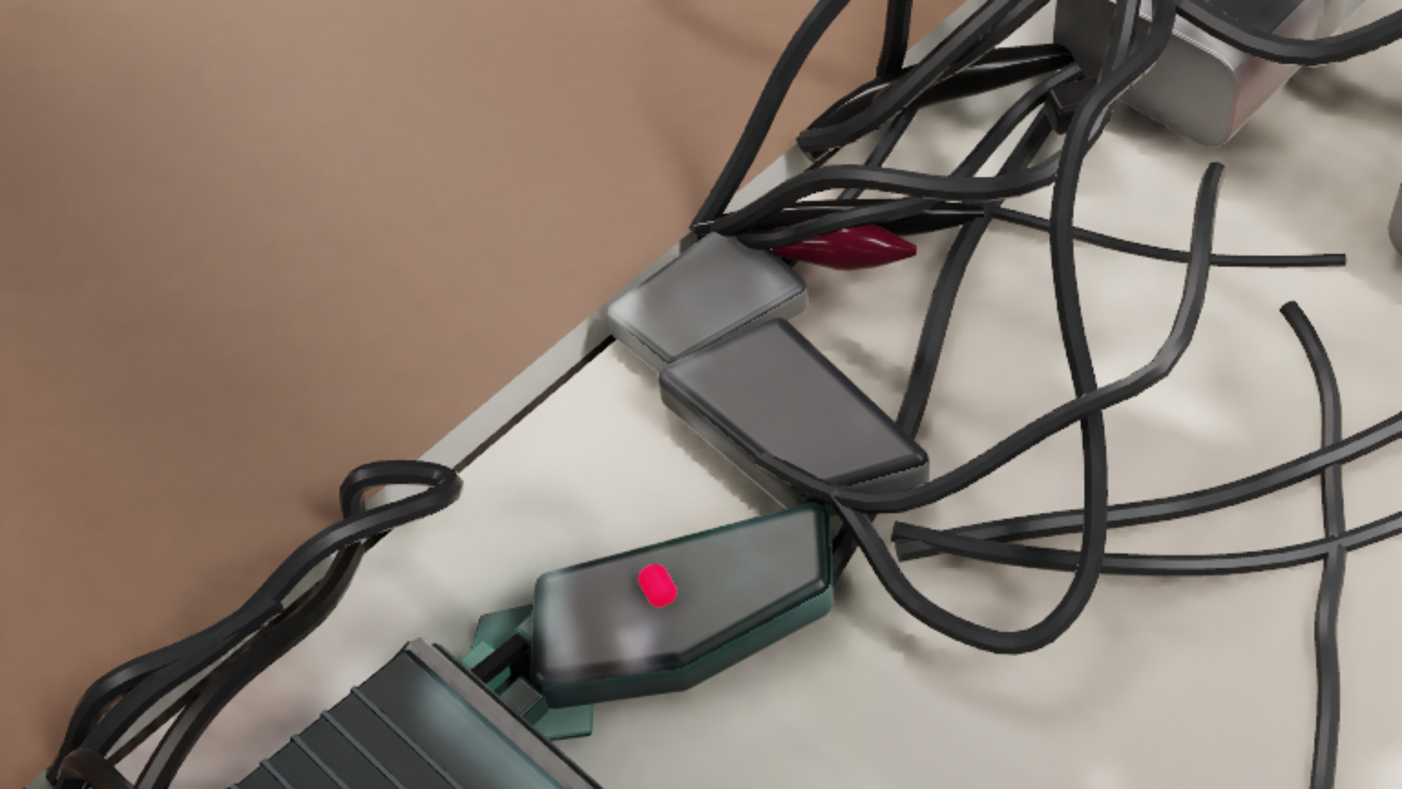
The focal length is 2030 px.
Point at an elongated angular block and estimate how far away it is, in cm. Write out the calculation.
Pixel: (577, 638)
Endpoints: (628, 551), (691, 688)
Span in the image = sqrt((691 - 628)^2 + (688 - 551)^2) = 151 px
Physical span: about 3.4 cm
Distance = focal length * physical span / span in the image = 2030 * 3.4 / 151 = 45.7 cm
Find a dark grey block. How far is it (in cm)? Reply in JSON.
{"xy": [837, 437], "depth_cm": 46.7}
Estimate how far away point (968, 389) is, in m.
0.490
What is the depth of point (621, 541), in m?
0.472
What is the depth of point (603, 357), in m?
0.504
